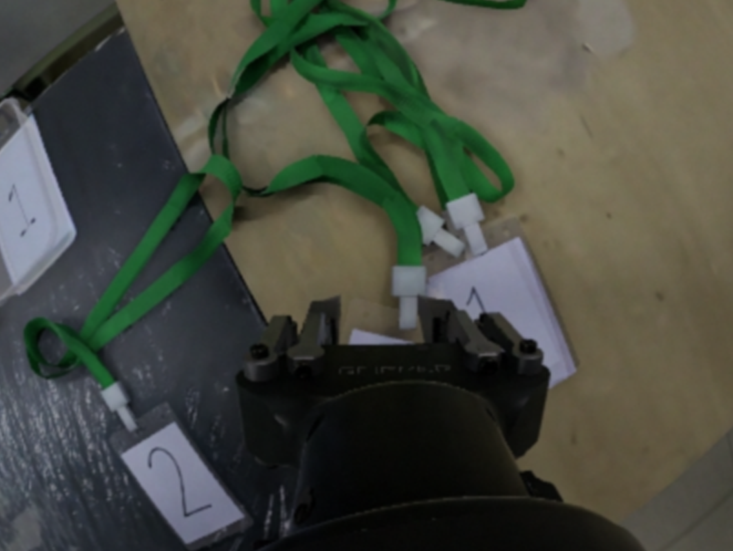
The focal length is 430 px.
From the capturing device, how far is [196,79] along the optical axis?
0.30 metres

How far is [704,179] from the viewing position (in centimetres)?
28.0

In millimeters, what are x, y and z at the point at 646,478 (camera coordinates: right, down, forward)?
(230, 173, 280)

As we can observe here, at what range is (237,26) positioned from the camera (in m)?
0.30

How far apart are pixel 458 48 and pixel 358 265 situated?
18.1cm

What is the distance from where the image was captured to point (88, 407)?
1.001 ft

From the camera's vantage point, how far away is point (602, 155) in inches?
11.23

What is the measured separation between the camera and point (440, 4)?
0.961ft

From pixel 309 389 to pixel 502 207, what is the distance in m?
0.22

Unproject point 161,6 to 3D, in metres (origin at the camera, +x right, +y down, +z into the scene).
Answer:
(-0.187, -0.240, 0.306)

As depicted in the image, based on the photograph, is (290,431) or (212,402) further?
(212,402)

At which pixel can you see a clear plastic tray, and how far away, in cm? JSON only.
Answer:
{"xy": [19, 219], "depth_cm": 31.0}

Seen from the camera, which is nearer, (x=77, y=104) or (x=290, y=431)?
(x=290, y=431)

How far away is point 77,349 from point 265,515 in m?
0.20

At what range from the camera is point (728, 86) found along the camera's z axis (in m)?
0.28

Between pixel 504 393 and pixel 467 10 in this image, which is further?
pixel 467 10

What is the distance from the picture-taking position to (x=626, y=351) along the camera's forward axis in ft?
0.93

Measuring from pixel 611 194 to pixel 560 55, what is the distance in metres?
0.12

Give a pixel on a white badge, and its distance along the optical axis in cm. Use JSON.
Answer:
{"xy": [170, 451], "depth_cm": 29.8}
